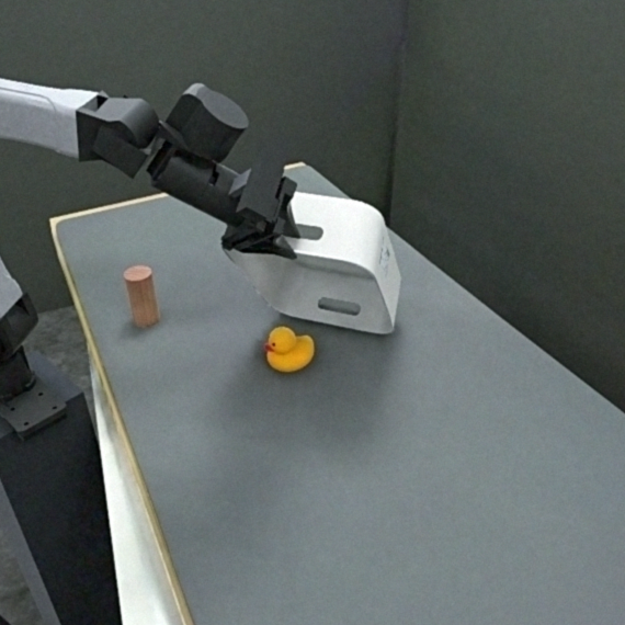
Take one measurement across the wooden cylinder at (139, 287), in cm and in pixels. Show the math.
Actual size ≈ 10.1 cm
Edges: (136, 266), (147, 326)
Size in the image = √((147 − 136)² + (326 − 266)²) = 61 px
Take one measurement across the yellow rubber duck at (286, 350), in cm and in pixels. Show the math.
Actual size ≈ 6.8 cm
Edges: (268, 343), (310, 359)
Size in the image = √((310 − 268)² + (359 − 343)²) = 45 px
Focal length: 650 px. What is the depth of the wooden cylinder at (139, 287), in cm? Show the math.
Depth = focal length × actual size / size in the image = 650 × 10.1 / 61 = 107.6 cm
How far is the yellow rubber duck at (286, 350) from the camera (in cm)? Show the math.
Depth = focal length × actual size / size in the image = 650 × 6.8 / 45 = 98.2 cm
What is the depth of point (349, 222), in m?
0.826
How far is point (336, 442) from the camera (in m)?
0.862
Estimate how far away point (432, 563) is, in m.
0.715
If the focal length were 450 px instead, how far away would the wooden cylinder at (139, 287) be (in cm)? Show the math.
Depth = focal length × actual size / size in the image = 450 × 10.1 / 61 = 74.5 cm
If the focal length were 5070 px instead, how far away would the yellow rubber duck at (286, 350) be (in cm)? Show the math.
Depth = focal length × actual size / size in the image = 5070 × 6.8 / 45 = 766.1 cm
